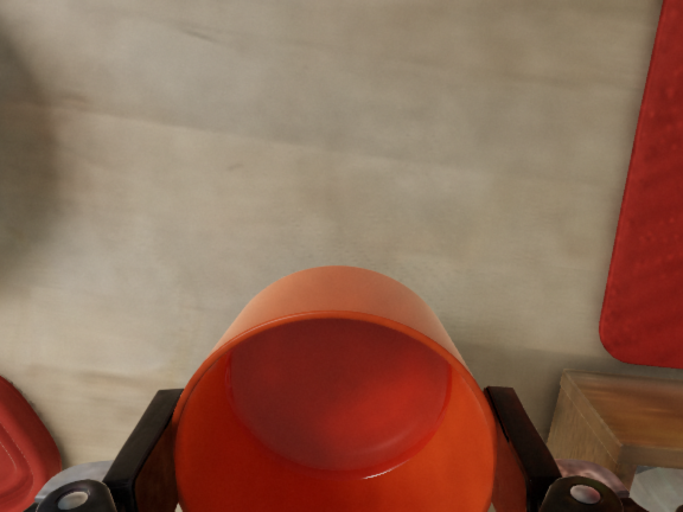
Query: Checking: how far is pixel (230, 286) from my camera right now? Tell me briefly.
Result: It's about 22.3 centimetres away.
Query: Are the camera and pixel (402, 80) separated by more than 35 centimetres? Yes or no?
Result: No
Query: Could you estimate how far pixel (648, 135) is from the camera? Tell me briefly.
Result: Roughly 20.3 centimetres.
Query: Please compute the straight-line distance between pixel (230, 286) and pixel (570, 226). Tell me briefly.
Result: Around 12.9 centimetres, point to point.
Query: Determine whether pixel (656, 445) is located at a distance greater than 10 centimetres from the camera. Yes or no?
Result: Yes
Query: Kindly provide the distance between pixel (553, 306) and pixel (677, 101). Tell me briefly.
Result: Somewhere around 8.4 centimetres.
